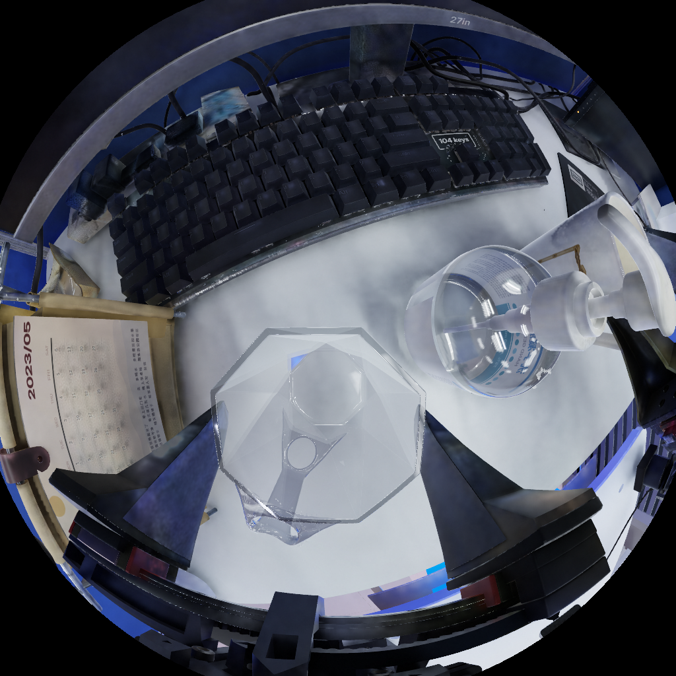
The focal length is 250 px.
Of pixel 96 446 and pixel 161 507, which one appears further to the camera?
pixel 96 446

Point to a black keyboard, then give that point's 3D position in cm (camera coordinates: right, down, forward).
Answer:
[193,241], at (-10.4, -6.9, 15.0)

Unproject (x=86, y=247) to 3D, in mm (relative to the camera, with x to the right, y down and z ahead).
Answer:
(-325, -117, 190)

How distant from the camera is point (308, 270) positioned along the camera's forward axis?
187mm

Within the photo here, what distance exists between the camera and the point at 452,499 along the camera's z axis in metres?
0.065

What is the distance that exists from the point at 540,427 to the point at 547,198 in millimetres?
260

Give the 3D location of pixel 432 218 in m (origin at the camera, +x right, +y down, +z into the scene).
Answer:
(0.081, -0.102, 0.188)

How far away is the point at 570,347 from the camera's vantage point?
0.207 ft

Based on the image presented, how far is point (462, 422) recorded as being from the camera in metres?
0.184

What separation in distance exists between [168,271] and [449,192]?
22.9 cm

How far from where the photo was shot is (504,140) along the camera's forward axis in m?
0.148

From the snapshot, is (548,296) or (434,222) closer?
(548,296)

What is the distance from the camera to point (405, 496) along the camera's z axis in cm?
18.3

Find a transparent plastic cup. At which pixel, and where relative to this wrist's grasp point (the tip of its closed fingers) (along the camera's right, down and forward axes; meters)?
(322, 396), offset (-0.003, 0.009, 0.072)

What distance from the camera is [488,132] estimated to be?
14.4 centimetres

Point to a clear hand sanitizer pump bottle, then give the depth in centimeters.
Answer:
[490, 309], 9.1 centimeters

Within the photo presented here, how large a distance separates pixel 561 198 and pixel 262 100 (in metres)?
0.387

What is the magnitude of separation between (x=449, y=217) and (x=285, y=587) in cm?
42.1

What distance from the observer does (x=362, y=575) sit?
0.180 meters

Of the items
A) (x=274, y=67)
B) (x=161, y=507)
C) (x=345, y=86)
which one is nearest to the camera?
(x=161, y=507)
